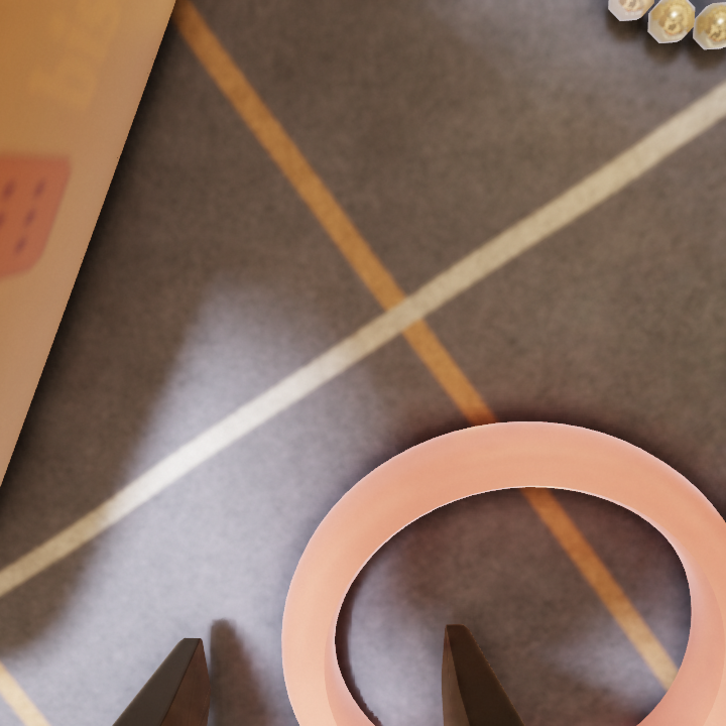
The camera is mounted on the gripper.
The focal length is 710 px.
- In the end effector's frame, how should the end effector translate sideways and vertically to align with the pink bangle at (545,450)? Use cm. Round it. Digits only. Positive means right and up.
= (+3, +4)
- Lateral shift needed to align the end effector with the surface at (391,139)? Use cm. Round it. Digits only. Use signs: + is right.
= +1
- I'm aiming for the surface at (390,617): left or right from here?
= right
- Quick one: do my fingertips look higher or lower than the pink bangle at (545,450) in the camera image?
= lower
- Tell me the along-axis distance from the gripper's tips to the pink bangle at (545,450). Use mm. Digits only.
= 6
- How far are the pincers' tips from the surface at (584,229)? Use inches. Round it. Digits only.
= 3
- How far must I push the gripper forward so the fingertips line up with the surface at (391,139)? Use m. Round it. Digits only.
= 0.03
